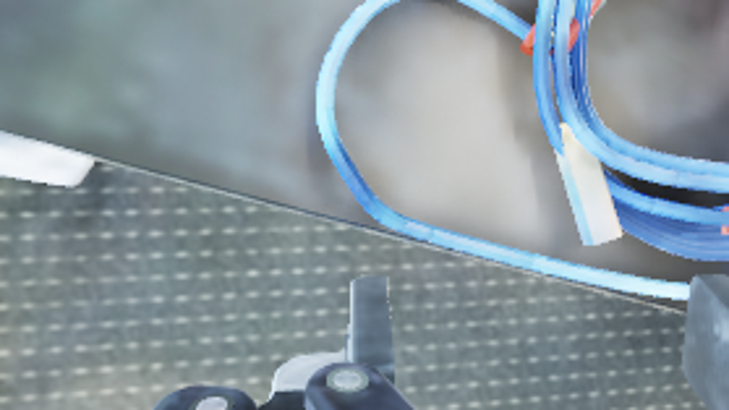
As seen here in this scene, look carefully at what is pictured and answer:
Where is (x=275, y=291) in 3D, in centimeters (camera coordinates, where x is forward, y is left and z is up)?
(95.7, 9.8, -9.5)

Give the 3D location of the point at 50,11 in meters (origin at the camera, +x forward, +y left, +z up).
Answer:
(0.268, 0.097, 0.060)

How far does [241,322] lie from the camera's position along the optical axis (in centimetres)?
94.6

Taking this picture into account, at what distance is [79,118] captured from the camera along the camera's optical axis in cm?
26.9

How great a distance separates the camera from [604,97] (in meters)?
0.311

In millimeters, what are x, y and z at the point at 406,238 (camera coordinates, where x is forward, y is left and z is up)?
(292, -14, -11)

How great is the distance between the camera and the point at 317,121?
0.286 m

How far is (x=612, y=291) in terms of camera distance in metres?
0.308

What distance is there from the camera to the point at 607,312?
1.049 meters

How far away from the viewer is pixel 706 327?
0.517 ft

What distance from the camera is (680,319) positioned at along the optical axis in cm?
107.1

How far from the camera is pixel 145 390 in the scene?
36.18 inches

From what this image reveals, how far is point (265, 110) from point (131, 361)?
2.291 ft
